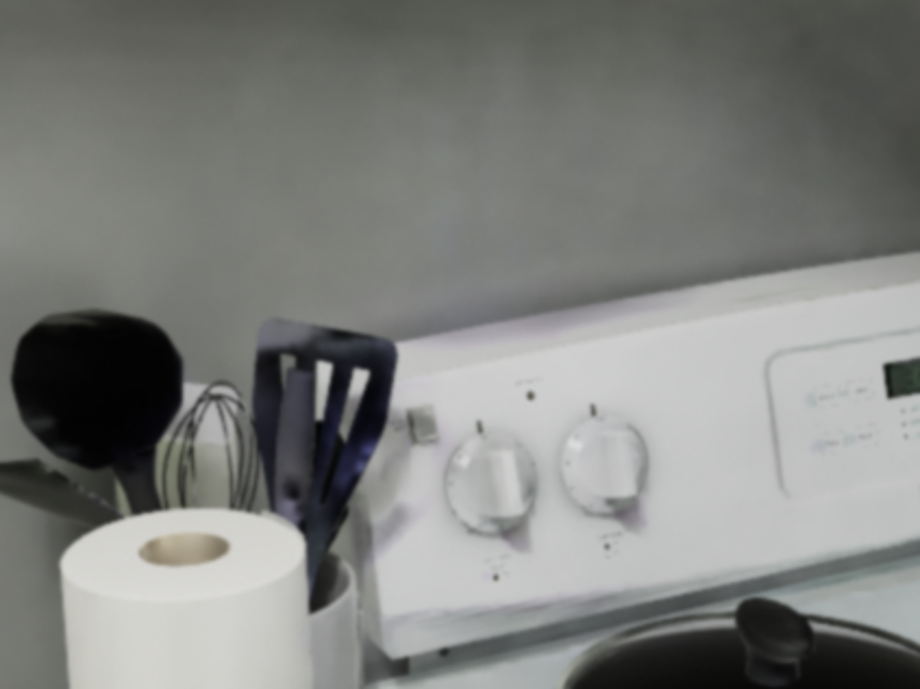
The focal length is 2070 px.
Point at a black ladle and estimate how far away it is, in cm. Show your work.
Position in the image: (85, 401)
Opposite edges: (13, 393), (171, 422)
Size in pixels = √((171 − 13)² + (422 − 393)²) = 161 px
Physical size ≈ 8.3 cm
Distance from the camera = focal length × physical size / size in pixels = 2070 × 8.3 / 161 = 106.7 cm
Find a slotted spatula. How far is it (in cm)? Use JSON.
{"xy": [290, 455], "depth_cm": 107.5}
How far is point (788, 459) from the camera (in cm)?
125.4
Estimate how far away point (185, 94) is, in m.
1.118
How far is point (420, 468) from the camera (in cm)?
113.9
